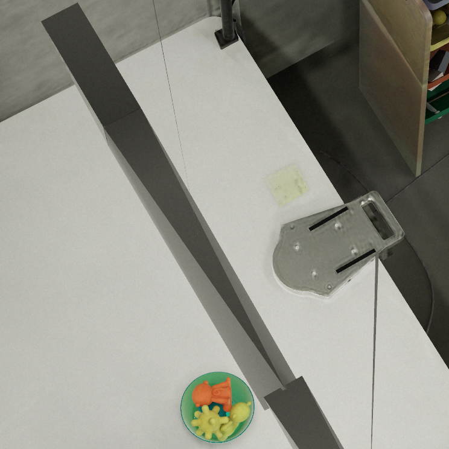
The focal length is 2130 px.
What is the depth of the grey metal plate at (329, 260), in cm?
461.8
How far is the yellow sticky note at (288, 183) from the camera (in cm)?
463.6
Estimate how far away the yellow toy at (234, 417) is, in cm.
436.4
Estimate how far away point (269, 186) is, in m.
4.571
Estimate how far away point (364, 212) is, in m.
4.547
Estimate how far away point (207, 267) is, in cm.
263.8
